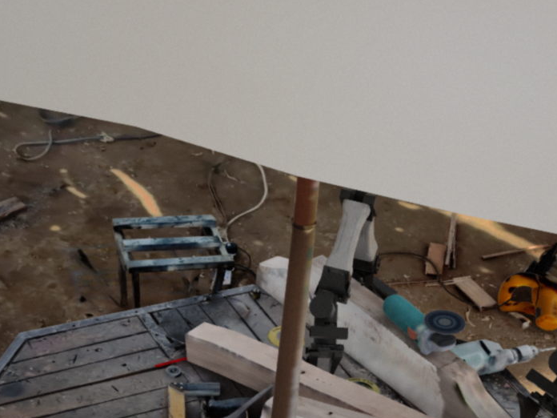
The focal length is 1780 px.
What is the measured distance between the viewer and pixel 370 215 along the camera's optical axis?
14.750 feet

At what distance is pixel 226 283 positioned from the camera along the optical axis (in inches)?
234.97

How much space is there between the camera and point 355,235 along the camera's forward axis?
4397 millimetres

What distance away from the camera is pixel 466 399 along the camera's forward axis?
4.216 metres

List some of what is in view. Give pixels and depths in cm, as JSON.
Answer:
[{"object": "yellow square ruler", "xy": [198, 388], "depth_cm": 432.8}, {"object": "metal stand", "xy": [216, 248], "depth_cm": 566.4}]

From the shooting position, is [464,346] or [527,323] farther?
[527,323]

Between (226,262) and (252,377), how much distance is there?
4.222ft

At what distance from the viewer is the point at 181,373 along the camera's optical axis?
4389 mm

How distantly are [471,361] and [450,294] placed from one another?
1608 mm

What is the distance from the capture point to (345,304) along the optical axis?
4.489 metres

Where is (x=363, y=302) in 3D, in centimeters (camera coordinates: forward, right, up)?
(446.6, 21.4, -23.4)

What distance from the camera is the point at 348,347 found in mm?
4520

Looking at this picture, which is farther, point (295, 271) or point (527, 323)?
point (527, 323)

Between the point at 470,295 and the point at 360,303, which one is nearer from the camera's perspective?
the point at 360,303

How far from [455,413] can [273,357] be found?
0.458m

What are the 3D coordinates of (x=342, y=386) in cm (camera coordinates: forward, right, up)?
(418.7, 15.0, -41.7)

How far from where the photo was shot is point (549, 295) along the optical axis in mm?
5890

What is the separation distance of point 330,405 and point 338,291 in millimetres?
396
